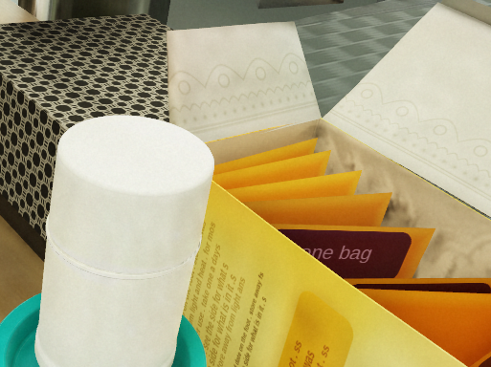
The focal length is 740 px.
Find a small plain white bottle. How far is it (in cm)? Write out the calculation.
Location: (93, 344)
Endpoints: (41, 298), (181, 317)
Apparent size = √((181 - 41)² + (317 - 298)²) = 141 px
Real size ≈ 3.1 cm
Distance = focal length × real size / apparent size = 740 × 3.1 / 141 = 16.3 cm
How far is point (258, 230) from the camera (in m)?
0.195
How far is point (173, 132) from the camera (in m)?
0.162
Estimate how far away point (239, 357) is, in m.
0.210
